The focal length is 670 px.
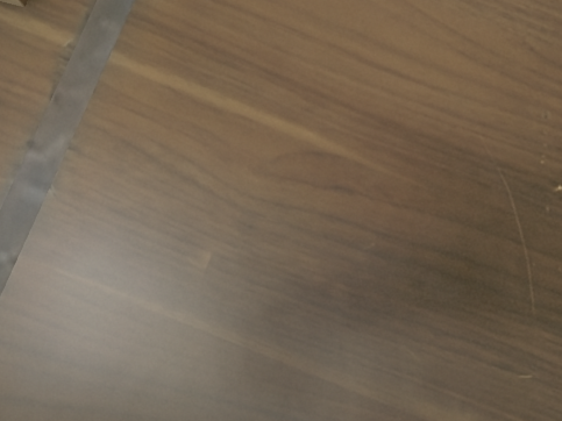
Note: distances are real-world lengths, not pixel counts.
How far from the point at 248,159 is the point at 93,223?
0.273 feet

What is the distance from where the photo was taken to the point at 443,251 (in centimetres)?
33.3

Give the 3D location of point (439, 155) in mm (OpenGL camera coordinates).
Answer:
(80, 28, -338)

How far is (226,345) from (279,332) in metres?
0.027

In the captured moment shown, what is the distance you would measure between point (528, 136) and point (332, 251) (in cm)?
11.7

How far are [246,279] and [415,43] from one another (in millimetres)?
149

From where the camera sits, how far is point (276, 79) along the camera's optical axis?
0.340m

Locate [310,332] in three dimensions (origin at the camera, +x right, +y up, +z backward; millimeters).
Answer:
(14, -59, -328)

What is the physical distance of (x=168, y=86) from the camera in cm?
33.8

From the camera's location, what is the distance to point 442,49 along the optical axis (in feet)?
1.127

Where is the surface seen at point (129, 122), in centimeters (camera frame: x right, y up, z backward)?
(-7.6, 4.4, -33.6)

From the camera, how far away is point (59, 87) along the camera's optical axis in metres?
0.336

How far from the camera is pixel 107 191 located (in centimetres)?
33.2

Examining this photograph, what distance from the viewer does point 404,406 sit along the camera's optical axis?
1.067ft

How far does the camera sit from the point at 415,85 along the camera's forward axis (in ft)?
1.119

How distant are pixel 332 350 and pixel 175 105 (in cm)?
14.5

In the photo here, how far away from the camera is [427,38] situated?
13.53 inches

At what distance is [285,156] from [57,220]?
0.118m
